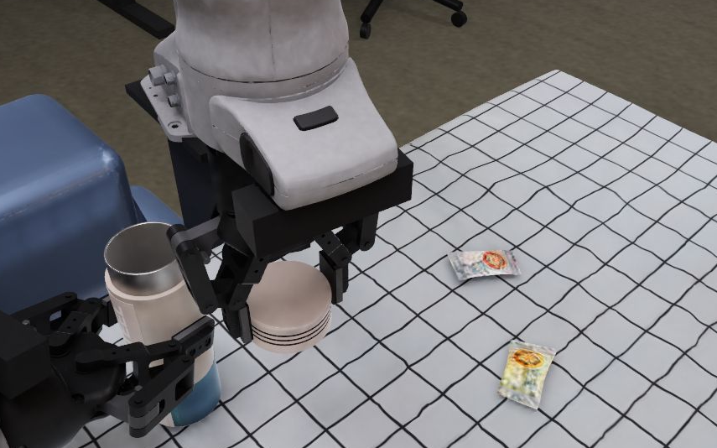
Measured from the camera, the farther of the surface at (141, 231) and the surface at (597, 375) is the surface at (597, 375).
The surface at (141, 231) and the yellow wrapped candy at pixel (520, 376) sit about 0.326 m from each other.
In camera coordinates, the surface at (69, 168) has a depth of 0.815 m.
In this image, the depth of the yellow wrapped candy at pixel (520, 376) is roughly 0.621 m.
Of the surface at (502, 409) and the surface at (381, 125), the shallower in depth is the surface at (381, 125).
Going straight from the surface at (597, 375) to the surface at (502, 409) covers 0.093 m.
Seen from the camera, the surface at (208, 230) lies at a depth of 0.440 m.
